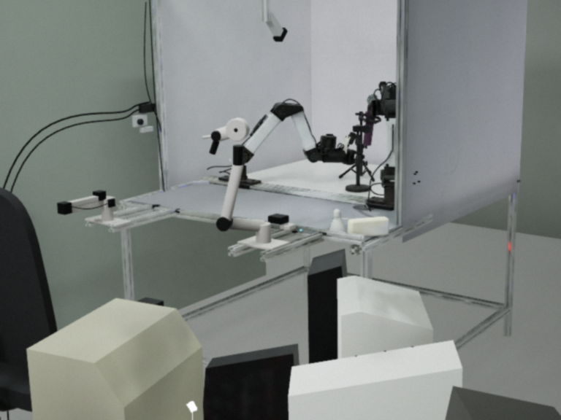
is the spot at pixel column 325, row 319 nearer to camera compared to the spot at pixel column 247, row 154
Yes

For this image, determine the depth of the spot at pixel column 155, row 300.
276 cm

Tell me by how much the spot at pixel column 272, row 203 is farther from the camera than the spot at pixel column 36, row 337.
116 cm

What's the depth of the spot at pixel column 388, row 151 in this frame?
352 cm

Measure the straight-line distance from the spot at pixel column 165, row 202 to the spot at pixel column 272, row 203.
45 cm

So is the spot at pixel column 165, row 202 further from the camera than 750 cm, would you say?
No

